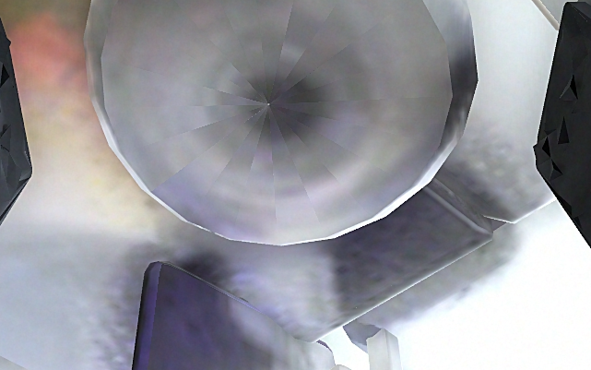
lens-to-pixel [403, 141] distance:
0.083 metres.
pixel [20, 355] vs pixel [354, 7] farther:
Pixel [20, 355].
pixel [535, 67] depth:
0.115 metres.
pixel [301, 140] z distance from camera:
0.084 metres.
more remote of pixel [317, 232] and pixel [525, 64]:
Pixel [525, 64].
